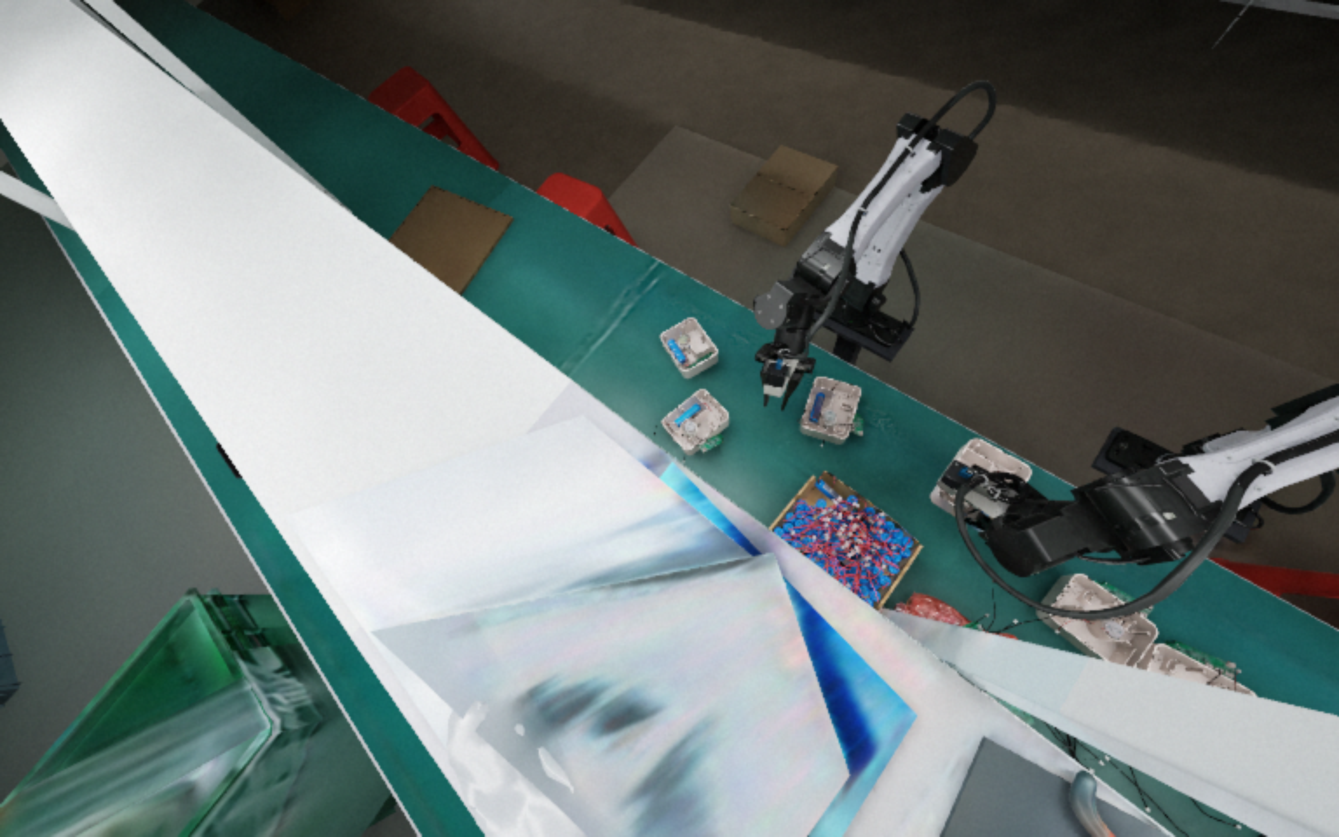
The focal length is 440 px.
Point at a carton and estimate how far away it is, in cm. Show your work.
Location: (774, 217)
Edges: (752, 231), (813, 157)
Span in the image = √((813 - 752)² + (231 - 157)²) = 96 px
Actual span ≈ 42.0 cm
Depth = focal length · actual span / span in the image = 440 · 42.0 / 96 = 192.5 cm
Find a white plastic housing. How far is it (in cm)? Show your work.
Location: (846, 415)
Edges: (806, 404), (864, 420)
Span in the image = √((864 - 806)² + (420 - 404)²) = 60 px
Actual span ≈ 12.5 cm
Depth = focal length · actual span / span in the image = 440 · 12.5 / 60 = 91.7 cm
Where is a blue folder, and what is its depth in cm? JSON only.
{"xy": [872, 726], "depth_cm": 38.7}
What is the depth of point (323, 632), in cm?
102.6
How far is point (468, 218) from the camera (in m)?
1.400
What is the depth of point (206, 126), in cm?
101.4
